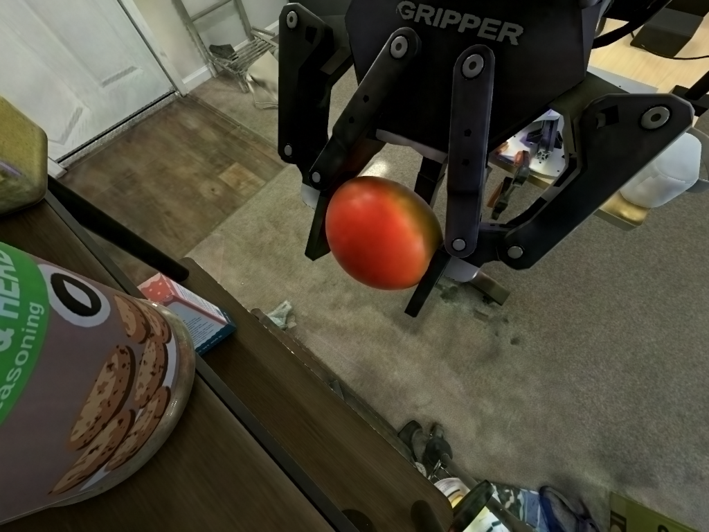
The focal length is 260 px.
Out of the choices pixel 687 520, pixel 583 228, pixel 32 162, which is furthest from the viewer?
pixel 583 228

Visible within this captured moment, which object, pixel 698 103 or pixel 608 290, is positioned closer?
pixel 698 103

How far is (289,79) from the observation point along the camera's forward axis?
0.366 ft

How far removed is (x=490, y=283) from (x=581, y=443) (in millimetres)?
624

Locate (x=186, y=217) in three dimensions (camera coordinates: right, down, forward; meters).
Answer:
(-0.963, -0.276, 1.496)

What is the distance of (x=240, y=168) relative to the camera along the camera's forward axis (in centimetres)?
162.5

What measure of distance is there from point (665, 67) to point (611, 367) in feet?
3.25

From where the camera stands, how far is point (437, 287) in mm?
1195

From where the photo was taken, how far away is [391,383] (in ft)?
3.43

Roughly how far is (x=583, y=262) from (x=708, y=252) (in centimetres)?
55.1

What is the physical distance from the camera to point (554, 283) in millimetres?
1165

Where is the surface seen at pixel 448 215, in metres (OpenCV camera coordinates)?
(0.036, -0.020, 0.101)

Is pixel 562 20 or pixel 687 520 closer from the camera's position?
pixel 562 20

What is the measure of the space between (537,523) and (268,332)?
1.09m

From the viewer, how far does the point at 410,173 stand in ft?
4.90

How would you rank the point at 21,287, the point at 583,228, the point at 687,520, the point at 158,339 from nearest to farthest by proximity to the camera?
the point at 21,287 < the point at 158,339 < the point at 687,520 < the point at 583,228

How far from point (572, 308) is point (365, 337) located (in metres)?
0.89

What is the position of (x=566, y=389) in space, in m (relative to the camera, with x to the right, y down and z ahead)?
(0.806, 0.469, 0.991)

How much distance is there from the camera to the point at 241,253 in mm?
1356

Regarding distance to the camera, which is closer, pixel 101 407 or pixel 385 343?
pixel 101 407

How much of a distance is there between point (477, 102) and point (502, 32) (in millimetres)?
20

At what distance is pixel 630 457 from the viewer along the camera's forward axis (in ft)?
2.94

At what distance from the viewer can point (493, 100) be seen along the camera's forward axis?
86 millimetres
